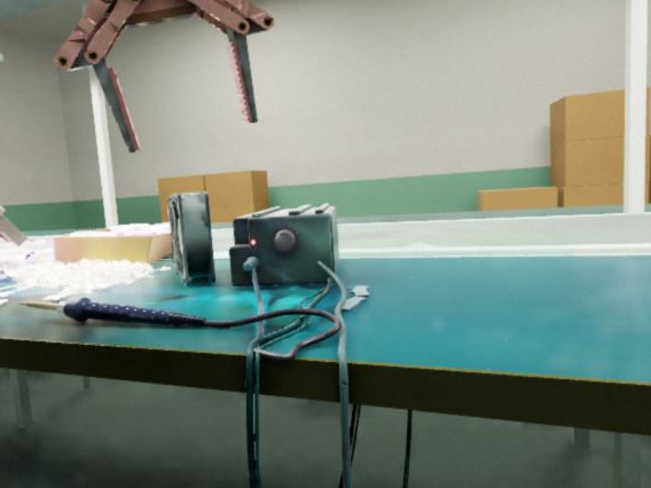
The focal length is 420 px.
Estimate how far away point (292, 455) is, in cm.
137.2
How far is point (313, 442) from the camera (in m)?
1.432
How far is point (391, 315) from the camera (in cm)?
37.1
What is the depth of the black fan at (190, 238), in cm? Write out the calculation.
True size ≈ 11.3 cm
Edge pixels: (187, 193), (194, 276)
Size in the image = √((194 - 187)² + (276 - 193)²) = 83 px
Distance from the camera = focal length · true size / size in the image = 420 · 11.3 / 83 = 57.2 cm
